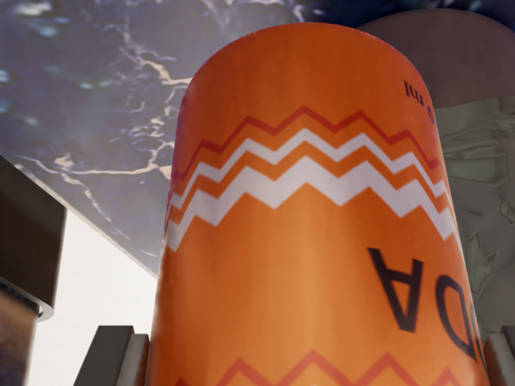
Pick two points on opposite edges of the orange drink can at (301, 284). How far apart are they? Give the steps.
Physical size ≈ 5.8 cm
Edges: (156, 284), (469, 284)
Apparent size = 469 − 156 = 313 px
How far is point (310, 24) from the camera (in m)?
0.145
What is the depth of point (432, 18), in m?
0.345
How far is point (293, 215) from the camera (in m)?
0.113
